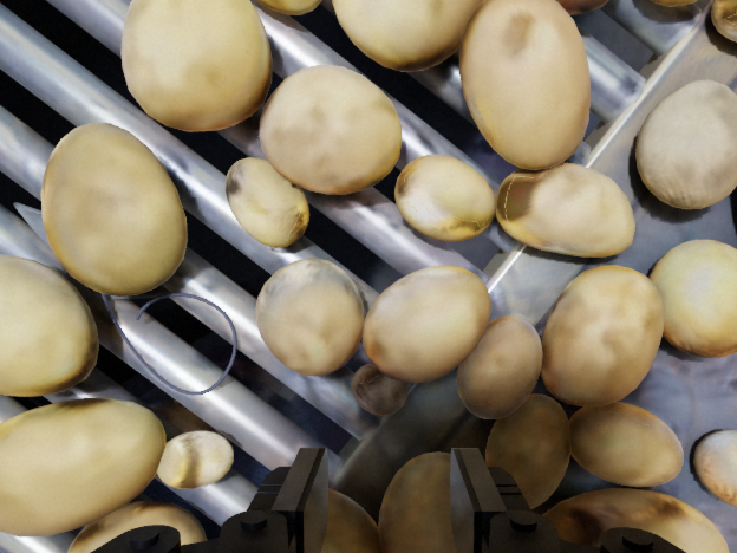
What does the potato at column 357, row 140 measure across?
Somewhere near 0.046 m.
